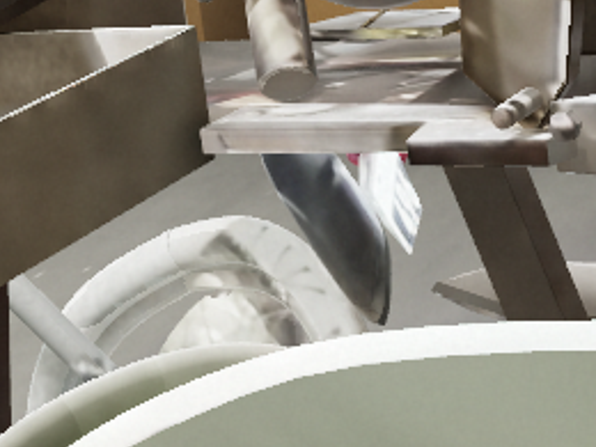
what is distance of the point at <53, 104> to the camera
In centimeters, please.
Approximately 170 centimetres.
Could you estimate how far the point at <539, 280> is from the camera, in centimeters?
Approximately 197 centimetres.
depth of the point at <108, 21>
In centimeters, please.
Approximately 195 centimetres.
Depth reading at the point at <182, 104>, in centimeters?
Approximately 182 centimetres.
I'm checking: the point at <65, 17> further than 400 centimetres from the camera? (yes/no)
No.
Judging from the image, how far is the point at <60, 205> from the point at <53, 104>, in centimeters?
Approximately 6 centimetres.
